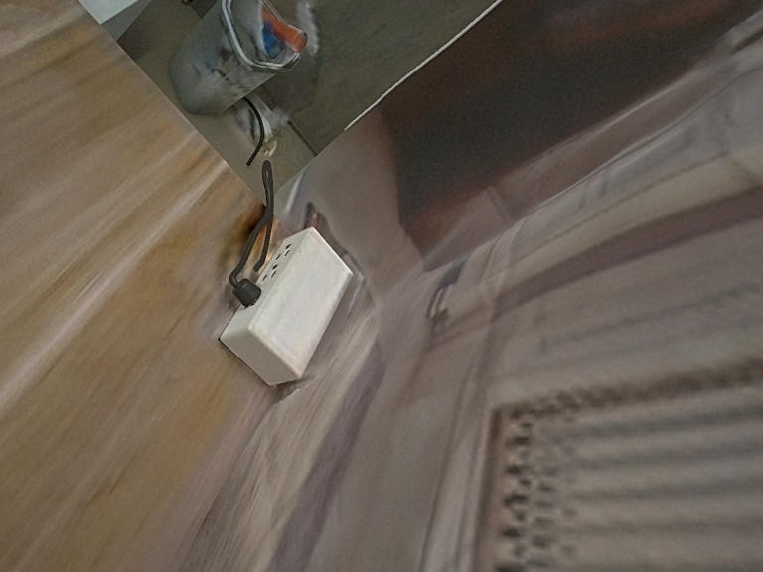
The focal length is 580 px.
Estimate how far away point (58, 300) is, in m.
0.418
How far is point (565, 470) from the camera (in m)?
0.227
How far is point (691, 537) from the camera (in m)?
0.186
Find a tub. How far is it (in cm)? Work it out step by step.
Position in the image: (196, 70)
Endpoints: (187, 112), (277, 10)
Span in the image = sqrt((277 - 187)^2 + (112 - 10)^2) = 136 px
Actual span: about 37.8 cm
Distance from the camera = focal length * actual span / span in the image = 580 * 37.8 / 136 = 161.2 cm
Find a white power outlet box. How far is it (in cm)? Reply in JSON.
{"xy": [279, 314], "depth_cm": 50.7}
